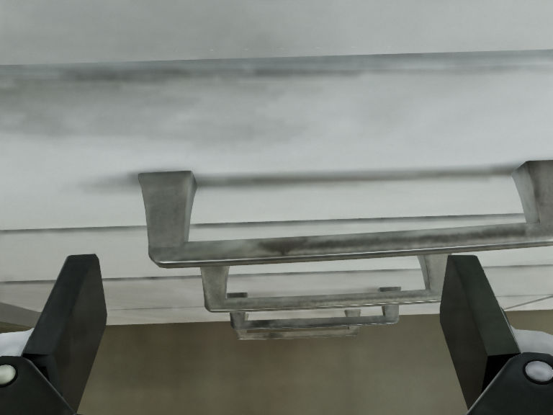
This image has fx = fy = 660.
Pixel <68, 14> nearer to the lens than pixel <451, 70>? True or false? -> true
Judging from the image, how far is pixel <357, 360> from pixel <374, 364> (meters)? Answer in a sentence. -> I'd say 0.025 m.
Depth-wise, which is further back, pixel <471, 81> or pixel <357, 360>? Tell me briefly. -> Pixel <357, 360>.
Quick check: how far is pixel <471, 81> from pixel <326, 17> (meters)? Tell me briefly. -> roughly 0.077 m
